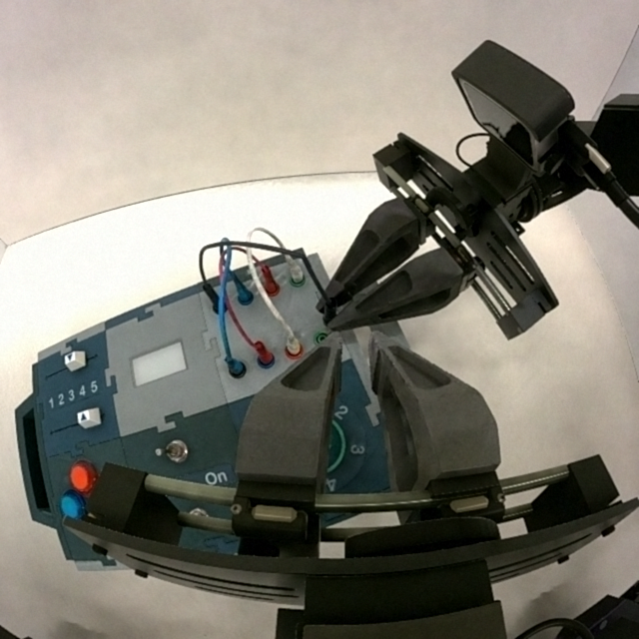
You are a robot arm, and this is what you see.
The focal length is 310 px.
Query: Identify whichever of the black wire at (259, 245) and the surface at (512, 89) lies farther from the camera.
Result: the black wire at (259, 245)
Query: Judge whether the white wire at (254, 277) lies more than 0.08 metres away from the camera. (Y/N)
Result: Y
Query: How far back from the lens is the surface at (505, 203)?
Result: approximately 13.7 centimetres
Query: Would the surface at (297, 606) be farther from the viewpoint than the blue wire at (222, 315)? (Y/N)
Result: Y
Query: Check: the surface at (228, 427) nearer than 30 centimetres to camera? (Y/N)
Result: Y
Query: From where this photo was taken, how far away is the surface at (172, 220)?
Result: approximately 40.4 centimetres
